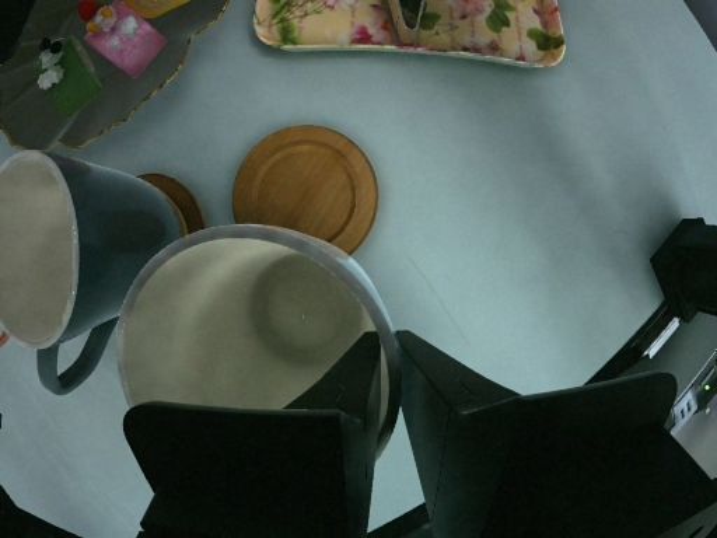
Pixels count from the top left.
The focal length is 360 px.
Prompt: How far is the green cake at (74, 74) from where the picture was taken in m?
Response: 0.167 m

Prompt: How far is the pink cake slice at (122, 39) from where the picture was taken in m?
Response: 0.164 m

Prompt: How far is the point at (623, 439) from where the picture was taken in m?
Response: 0.036 m

Prompt: How far is the point at (325, 20) from where the picture was taken in m?
Response: 0.204 m

Prompt: How far is the point at (37, 238) from where the picture was taken in m?
Response: 0.145 m

